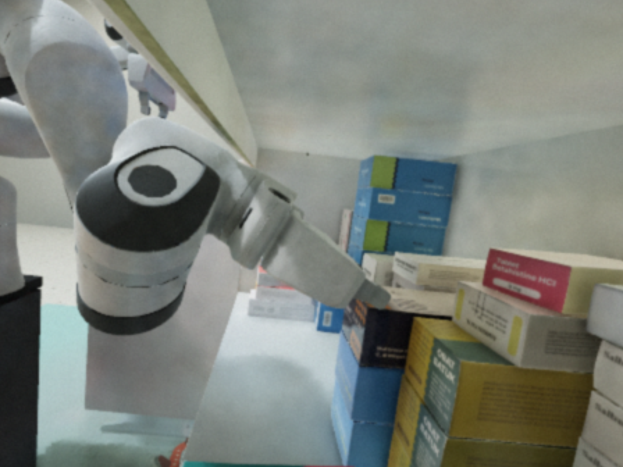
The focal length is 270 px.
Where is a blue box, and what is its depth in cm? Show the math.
Position in the image: (442, 179)
Edge pixels: (405, 191), (408, 158)
Size in pixels = √((408 - 405)² + (191 - 158)²) = 33 px
Actual size ≈ 6.3 cm
Depth = focal length × actual size / size in pixels = 270 × 6.3 / 33 = 51.5 cm
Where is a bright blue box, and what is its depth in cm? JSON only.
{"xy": [363, 446], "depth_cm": 28.5}
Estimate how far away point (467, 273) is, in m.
0.36
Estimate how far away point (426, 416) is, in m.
0.23
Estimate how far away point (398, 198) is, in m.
0.54
